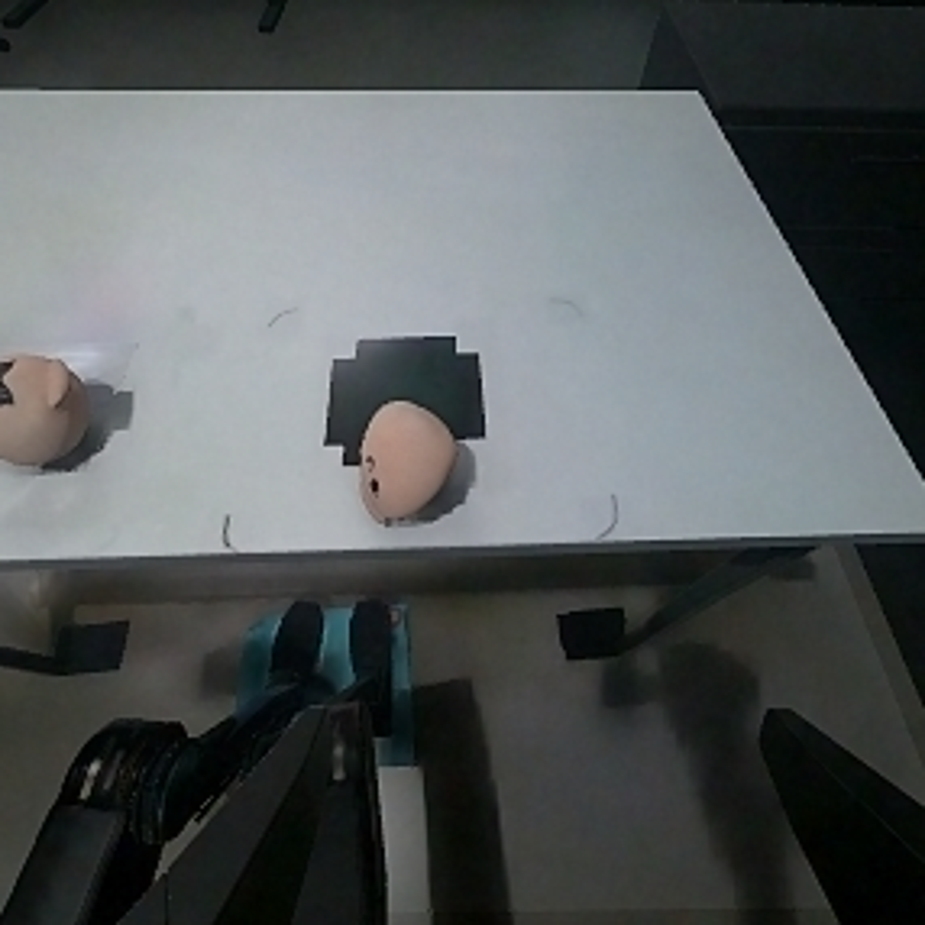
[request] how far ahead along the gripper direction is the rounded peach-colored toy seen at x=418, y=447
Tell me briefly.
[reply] 27.4 cm more.
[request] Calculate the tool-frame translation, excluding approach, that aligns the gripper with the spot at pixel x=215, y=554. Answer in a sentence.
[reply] The in-plane displacement from the gripper axis to the spot at pixel x=215, y=554 amounts to 21.8 cm to the left and 13.8 cm down.
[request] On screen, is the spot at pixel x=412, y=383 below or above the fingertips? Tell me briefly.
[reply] In the picture, the spot at pixel x=412, y=383 is above the fingertips.
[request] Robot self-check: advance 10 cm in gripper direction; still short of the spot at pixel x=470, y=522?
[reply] yes
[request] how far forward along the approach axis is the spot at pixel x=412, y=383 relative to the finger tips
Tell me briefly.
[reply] Close to 42.0 cm.
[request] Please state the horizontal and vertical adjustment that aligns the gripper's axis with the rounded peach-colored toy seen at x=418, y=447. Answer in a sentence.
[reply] The gripper should go 4.9 cm to the left and 4.4 cm down.
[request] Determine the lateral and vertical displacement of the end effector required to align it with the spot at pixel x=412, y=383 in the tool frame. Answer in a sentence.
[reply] In the gripper's frame, pointing the fingers straight at the spot at pixel x=412, y=383 calls for a shift of 6.7 cm to the left and 3.0 cm down.
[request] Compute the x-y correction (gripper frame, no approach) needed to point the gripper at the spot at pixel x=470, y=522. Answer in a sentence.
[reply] The alignment correction needed for the spot at pixel x=470, y=522 in gripper coordinates is 1.0 cm to the left and 12.2 cm down.
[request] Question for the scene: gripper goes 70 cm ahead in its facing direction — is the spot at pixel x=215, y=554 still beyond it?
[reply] no
